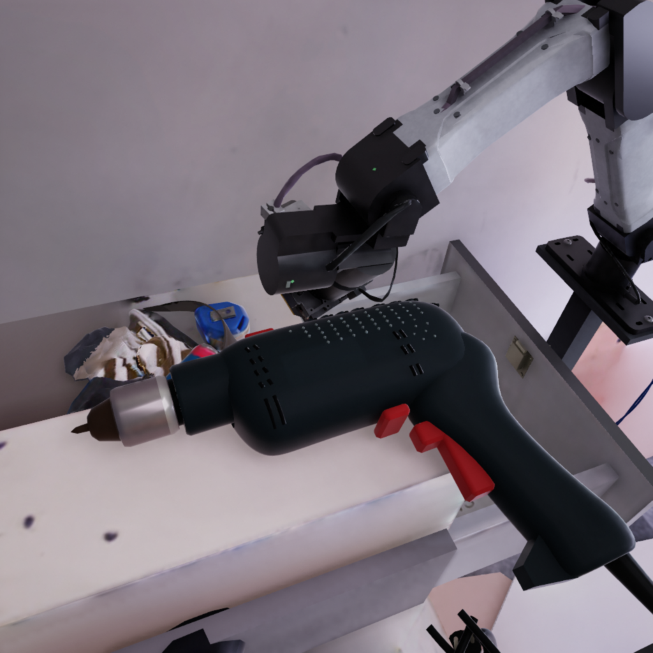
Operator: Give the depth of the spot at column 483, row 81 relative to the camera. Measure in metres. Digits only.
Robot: 0.438
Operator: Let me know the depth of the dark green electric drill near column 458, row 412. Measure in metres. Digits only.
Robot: 0.313
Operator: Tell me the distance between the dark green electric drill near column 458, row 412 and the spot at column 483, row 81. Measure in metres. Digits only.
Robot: 0.287
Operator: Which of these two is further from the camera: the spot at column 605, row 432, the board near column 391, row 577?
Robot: spot at column 605, row 432
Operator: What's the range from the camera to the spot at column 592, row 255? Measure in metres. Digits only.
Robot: 0.761
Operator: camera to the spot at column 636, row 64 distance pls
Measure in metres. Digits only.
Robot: 0.439
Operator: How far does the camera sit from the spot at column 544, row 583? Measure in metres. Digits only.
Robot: 0.273
